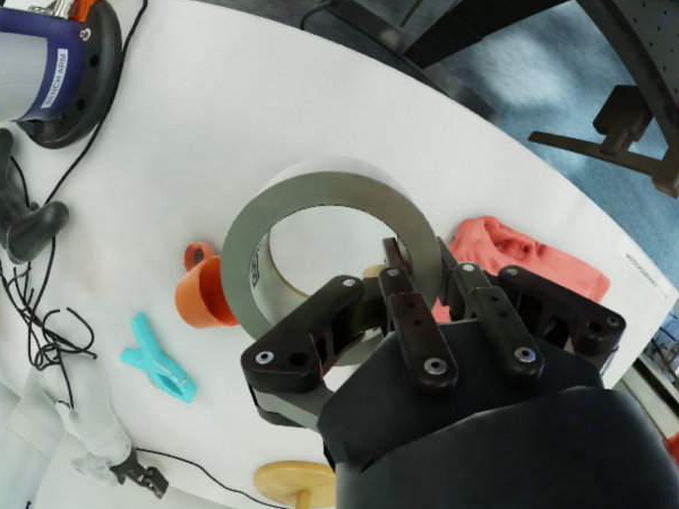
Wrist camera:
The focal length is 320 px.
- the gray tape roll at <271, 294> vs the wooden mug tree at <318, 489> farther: the wooden mug tree
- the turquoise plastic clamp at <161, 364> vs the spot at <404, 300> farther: the turquoise plastic clamp at <161, 364>
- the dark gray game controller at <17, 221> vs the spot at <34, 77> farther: the dark gray game controller at <17, 221>
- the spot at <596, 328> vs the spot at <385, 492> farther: the spot at <596, 328>
